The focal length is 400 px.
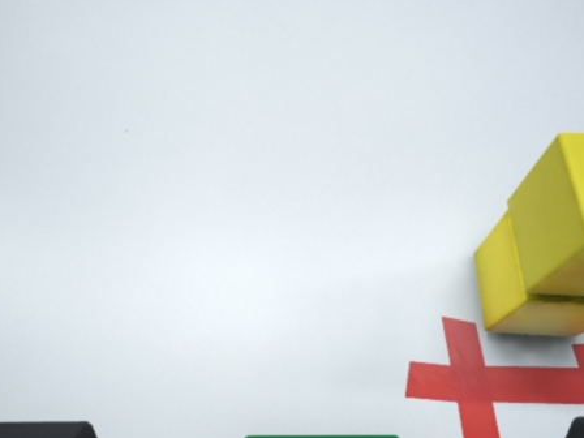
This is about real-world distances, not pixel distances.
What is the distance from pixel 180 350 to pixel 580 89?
0.340 metres

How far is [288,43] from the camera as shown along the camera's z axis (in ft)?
1.147

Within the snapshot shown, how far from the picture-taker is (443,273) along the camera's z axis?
0.233 m

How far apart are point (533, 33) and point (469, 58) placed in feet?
0.213

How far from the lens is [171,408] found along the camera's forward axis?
0.659 feet

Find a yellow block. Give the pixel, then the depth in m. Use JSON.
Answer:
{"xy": [574, 214], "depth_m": 0.141}

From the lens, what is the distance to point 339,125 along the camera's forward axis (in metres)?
0.298

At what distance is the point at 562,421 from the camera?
0.616 feet

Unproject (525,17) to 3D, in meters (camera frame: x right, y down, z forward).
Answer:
(0.202, -0.172, 0.352)

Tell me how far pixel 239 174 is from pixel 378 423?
178 mm

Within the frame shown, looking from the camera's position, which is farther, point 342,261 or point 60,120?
point 60,120

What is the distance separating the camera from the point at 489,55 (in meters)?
0.330

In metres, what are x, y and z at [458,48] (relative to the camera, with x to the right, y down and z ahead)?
(0.137, -0.139, 0.336)

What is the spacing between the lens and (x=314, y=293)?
0.754 ft

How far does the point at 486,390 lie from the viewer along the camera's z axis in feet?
0.647

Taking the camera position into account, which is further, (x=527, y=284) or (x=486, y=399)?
(x=486, y=399)

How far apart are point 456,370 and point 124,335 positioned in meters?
0.183

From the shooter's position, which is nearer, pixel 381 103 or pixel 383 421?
pixel 383 421
